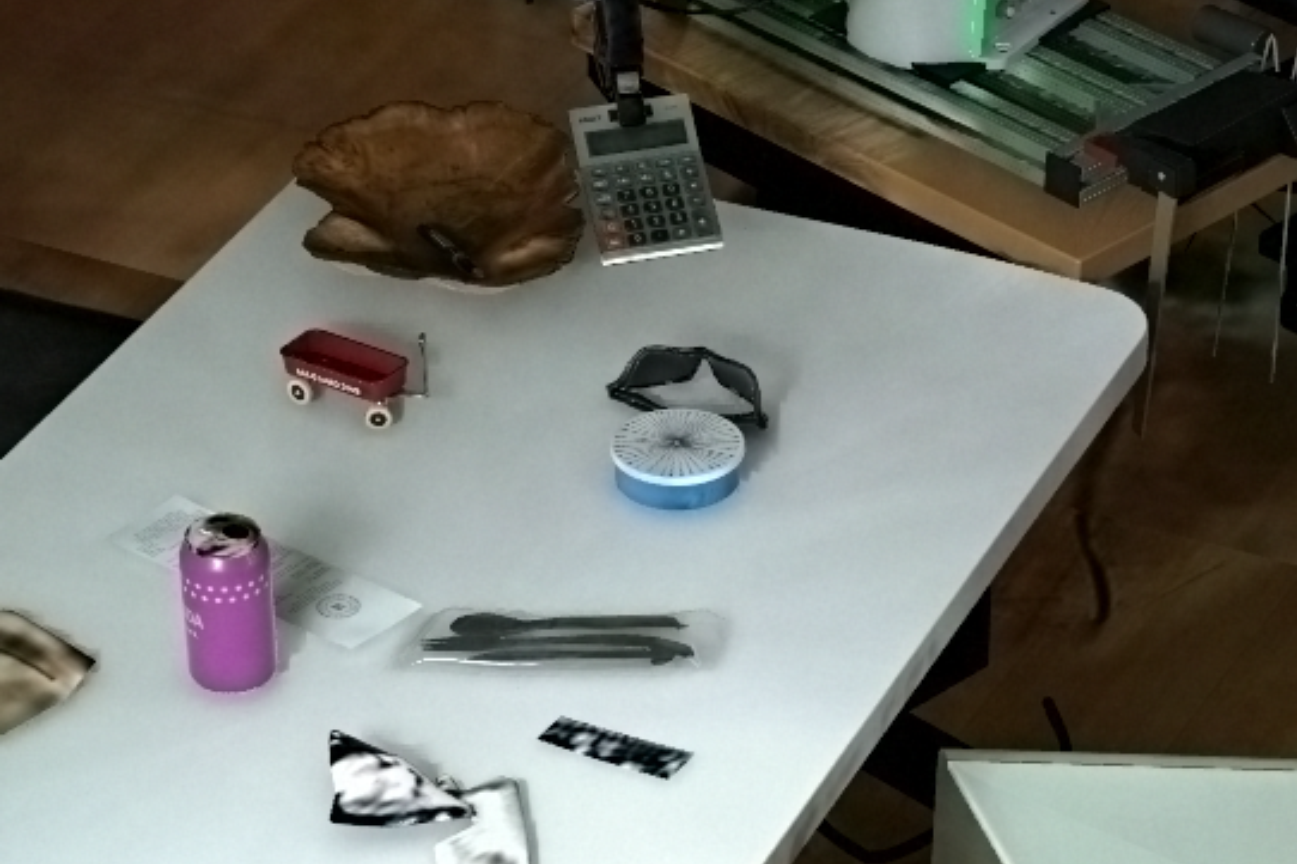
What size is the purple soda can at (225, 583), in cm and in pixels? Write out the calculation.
Physical size ~ 13.2 cm
Edges: (220, 512), (235, 693)
Apparent size = sqrt((235 - 220)**2 + (693 - 512)**2) = 182 px
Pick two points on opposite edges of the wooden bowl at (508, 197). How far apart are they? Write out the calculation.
Physical size ~ 21.1 cm
Edges: (320, 197), (576, 197)
Apparent size = 576 - 320 = 256 px
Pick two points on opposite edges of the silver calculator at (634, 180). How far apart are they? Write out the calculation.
Physical size ~ 9.7 cm
Edges: (586, 192), (703, 164)
Apparent size = sqrt((703 - 586)**2 + (192 - 164)**2) = 120 px
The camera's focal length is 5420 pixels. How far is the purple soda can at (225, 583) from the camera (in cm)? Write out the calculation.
Distance from the camera = focal length * physical size / apparent size = 5420 * 13.2 / 182 = 393.1 cm
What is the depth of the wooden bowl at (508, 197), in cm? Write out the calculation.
Distance from the camera = focal length * physical size / apparent size = 5420 * 21.1 / 256 = 446.7 cm
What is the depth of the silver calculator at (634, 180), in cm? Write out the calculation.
Distance from the camera = focal length * physical size / apparent size = 5420 * 9.7 / 120 = 438.1 cm
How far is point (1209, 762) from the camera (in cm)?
415.9
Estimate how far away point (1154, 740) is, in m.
5.225
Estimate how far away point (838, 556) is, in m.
4.119
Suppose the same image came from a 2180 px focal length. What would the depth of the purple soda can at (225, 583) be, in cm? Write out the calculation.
Distance from the camera = focal length * physical size / apparent size = 2180 * 13.2 / 182 = 158.1 cm
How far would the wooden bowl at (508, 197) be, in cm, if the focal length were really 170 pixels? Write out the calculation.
Distance from the camera = focal length * physical size / apparent size = 170 * 21.1 / 256 = 14.0 cm
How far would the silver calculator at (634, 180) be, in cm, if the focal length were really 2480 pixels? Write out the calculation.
Distance from the camera = focal length * physical size / apparent size = 2480 * 9.7 / 120 = 200.5 cm
